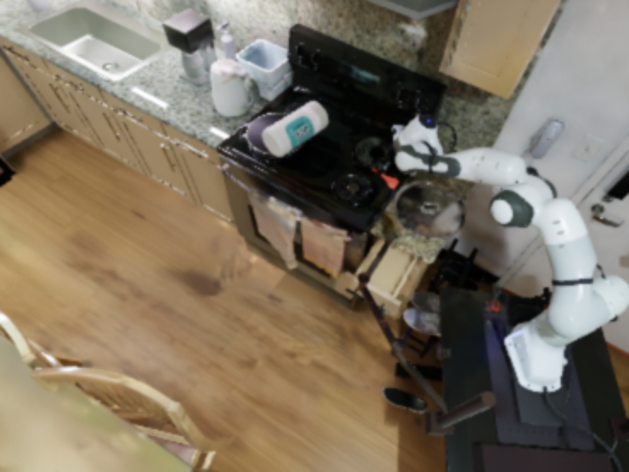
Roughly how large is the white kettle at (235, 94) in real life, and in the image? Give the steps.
Physical span: about 24.3 cm
Edges: (235, 61), (235, 115)
Span in the image = 115 - 61 = 54 px
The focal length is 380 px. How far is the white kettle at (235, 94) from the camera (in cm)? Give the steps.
Depth = focal length * physical span / span in the image = 380 * 24.3 / 54 = 171.0 cm
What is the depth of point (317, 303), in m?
2.274
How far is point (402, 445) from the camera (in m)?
1.902
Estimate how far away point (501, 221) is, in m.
1.044
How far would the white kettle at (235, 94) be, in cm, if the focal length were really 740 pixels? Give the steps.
Depth = focal length * physical span / span in the image = 740 * 24.3 / 54 = 333.0 cm
